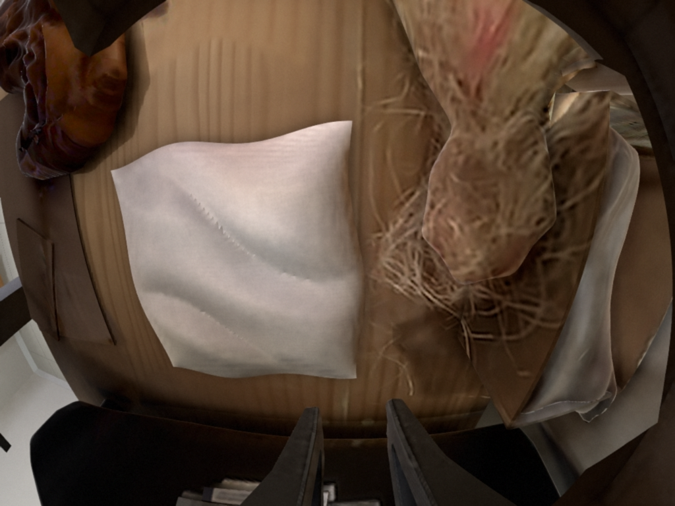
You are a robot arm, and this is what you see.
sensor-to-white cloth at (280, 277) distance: 14.2 cm
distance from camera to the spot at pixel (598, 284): 9.1 cm
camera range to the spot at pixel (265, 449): 16.0 cm
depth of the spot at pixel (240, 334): 15.5 cm
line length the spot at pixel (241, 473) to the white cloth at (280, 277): 12.9 cm
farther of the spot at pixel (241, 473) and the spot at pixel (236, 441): the spot at pixel (236, 441)
